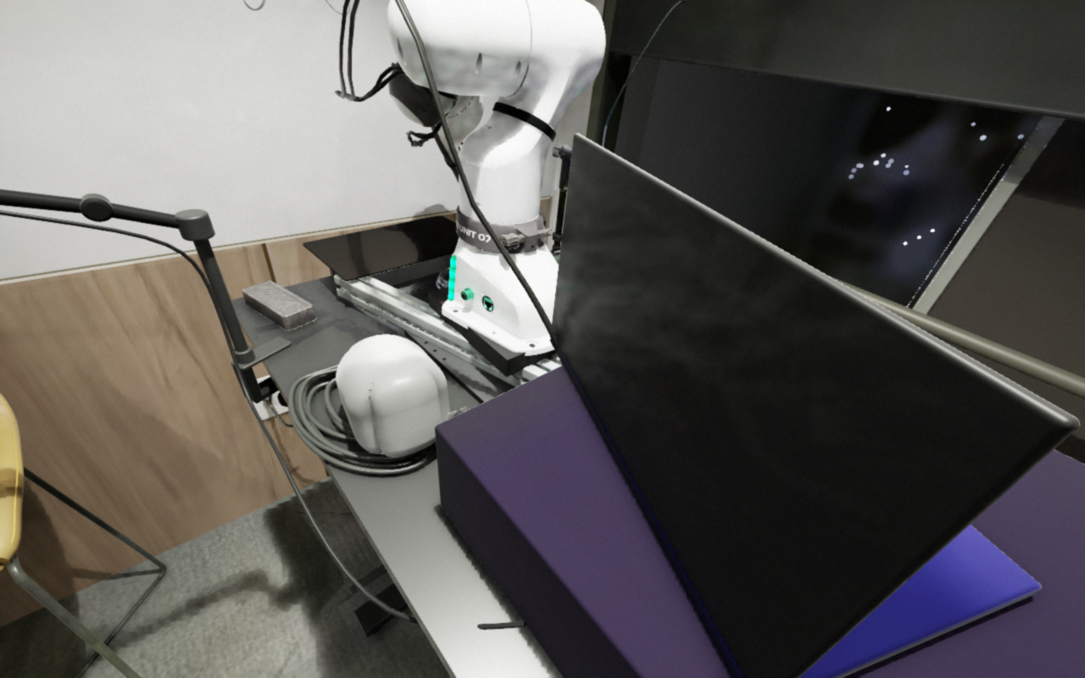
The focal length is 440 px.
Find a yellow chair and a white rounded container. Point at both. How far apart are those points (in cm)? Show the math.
Yellow chair: at (12, 519), depth ~ 59.5 cm
White rounded container: at (410, 392), depth ~ 43.5 cm
Offset across the image ~ 62.1 cm
Depth offset = 59.5 - 43.5 = 16.0 cm
Distance = sqrt(offset across the image**2 + depth offset**2) = sqrt(62.1**2 + 16.0**2) = 64.1 cm
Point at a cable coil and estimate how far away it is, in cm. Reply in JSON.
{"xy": [310, 429], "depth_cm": 50.7}
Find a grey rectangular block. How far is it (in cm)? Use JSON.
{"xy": [297, 313], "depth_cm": 67.9}
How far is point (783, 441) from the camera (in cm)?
19.6
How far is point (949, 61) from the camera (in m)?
0.846
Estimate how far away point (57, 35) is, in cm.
71.1
